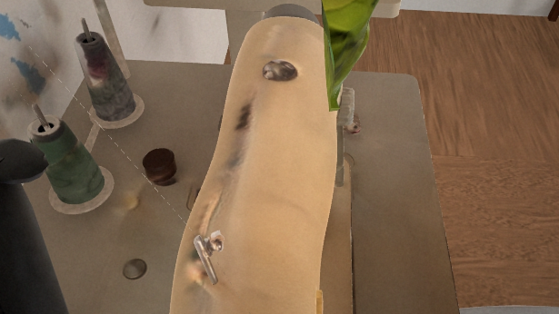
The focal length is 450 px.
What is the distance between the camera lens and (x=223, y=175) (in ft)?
1.158

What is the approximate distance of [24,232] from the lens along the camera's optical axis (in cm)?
8.2

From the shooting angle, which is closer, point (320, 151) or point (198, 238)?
point (198, 238)

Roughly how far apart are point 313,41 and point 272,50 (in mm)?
45

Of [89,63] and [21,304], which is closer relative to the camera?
[21,304]

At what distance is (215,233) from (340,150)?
1.073 feet

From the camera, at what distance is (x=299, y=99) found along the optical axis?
38.3 cm

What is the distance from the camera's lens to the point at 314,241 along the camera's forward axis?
0.326 meters

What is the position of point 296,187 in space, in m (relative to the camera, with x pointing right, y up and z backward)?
(0.013, -0.023, -0.339)

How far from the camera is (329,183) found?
1.205 feet

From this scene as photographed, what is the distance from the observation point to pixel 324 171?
36.4 cm

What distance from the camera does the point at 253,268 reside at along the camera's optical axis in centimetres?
29.6

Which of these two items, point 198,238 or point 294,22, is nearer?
point 198,238

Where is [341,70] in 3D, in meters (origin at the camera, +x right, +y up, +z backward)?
(0.029, 0.041, -0.212)

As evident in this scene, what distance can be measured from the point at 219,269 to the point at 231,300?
0.026 meters

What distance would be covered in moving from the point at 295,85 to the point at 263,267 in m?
0.165

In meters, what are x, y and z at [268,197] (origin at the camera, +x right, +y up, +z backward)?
(-0.008, -0.029, -0.331)

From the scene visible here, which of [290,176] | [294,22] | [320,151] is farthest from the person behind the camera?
[294,22]

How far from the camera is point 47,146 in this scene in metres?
0.495

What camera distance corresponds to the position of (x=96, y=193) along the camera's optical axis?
1.855 feet

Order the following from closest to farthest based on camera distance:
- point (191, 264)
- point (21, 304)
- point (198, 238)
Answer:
point (21, 304), point (198, 238), point (191, 264)

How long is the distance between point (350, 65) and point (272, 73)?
18.2 cm
